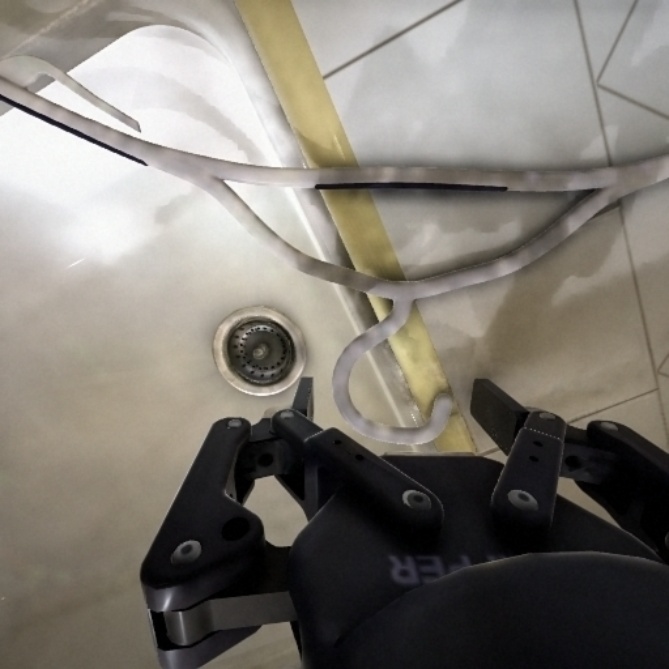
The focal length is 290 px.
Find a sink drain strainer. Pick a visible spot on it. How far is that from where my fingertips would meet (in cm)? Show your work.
Where the fingertips would meet: at (388, 384), depth ≈ 17.1 cm
Sink drain strainer: at (247, 350), depth ≈ 37.5 cm
Ahead = object depth - fingertip depth = 37.5 - 17.1 = 20.4 cm
Right of the fingertips ≈ -14.3 cm
Down from the fingertips ≈ -0.8 cm
Distance = sqrt(ahead^2 + right^2 + down^2) = sqrt(20.4^2 + (-14.3)^2 + (-0.8)^2) = 24.9 cm
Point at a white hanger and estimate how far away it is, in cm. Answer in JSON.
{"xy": [13, 75], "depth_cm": 12.6}
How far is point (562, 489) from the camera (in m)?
0.187
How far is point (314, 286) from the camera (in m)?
0.324
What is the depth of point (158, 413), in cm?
37.2
